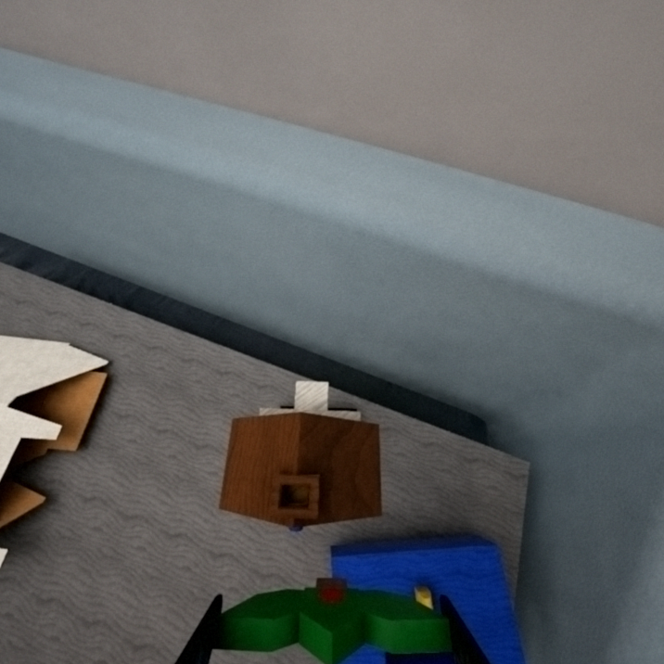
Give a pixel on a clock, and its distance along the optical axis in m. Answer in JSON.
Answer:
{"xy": [287, 466], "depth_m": 0.146}

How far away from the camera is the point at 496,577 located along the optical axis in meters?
0.308

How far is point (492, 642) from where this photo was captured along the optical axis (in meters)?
0.287

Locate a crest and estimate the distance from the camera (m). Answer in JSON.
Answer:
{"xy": [330, 605], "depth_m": 0.094}

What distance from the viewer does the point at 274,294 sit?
0.492 meters

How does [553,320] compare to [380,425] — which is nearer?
[553,320]

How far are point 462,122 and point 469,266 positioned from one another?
0.712 feet

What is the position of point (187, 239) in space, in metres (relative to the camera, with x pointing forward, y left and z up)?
(0.457, 0.225, 0.143)

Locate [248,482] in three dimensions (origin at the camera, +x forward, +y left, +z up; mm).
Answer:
(161, 47, -84)

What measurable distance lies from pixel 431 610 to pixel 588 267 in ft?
1.030

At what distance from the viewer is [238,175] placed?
1.082 ft

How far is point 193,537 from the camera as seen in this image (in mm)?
366

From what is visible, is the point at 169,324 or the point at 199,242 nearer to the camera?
the point at 199,242

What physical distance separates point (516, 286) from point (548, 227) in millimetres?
60

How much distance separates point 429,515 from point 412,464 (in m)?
0.063

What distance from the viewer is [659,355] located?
1.004ft

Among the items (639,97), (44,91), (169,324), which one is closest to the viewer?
(639,97)

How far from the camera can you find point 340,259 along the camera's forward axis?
36.6 centimetres

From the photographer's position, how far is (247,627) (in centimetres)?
8.6
